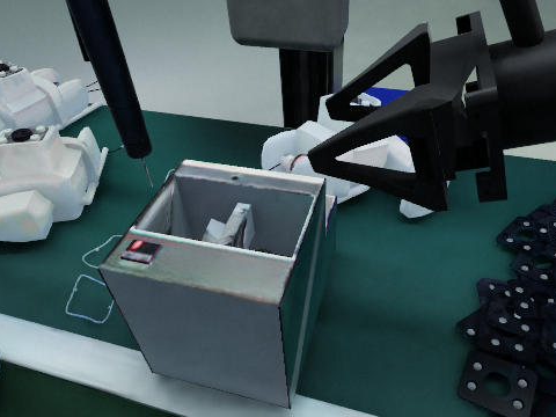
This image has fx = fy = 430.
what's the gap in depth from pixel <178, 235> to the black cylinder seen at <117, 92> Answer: Looks like 6.4 centimeters.
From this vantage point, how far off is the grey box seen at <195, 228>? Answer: It's roughly 40.2 centimeters from the lens.
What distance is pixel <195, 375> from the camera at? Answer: Around 36.4 centimeters.
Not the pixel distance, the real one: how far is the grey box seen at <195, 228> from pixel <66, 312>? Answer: Somewhere around 17.0 centimeters.
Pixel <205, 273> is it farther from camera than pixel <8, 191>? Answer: No
